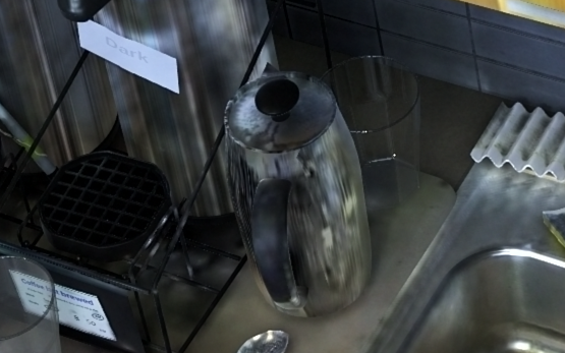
What is the distance between the coffee pot @ (271, 137) and the clear plastic container @ (14, 298), measured point to point in cm? Roughly is fine.

~28 cm

The spot at pixel (498, 8) or the clear plastic container @ (14, 298): which one is farther away from the camera?

the clear plastic container @ (14, 298)

Is it more than 400 cm from the camera to the coffee pot @ (271, 137)?

no

Find the distance between the spot at pixel (164, 340) and the camera. In cm, please. Roughly is fine.

~293 cm

is the spot at pixel (74, 103) further away than 170 cm from cam

yes

